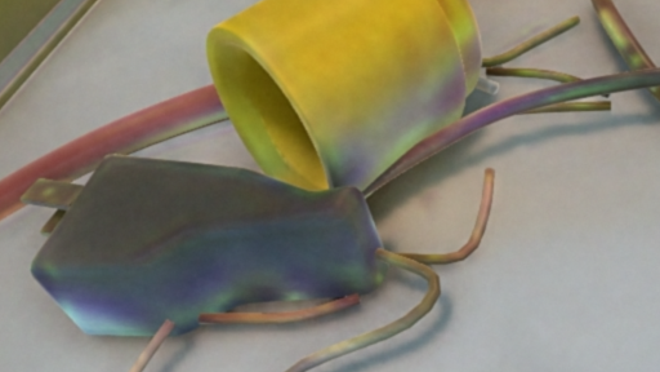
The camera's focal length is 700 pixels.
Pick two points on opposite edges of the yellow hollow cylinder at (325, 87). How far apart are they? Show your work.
Physical size ≈ 4.6 cm
Endpoints: (238, 136), (471, 8)
Size in the image = √((471 − 238)² + (136 − 8)²) = 266 px
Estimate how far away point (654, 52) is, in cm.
12.6
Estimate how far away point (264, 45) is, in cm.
9.5
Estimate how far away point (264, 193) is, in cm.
10.0
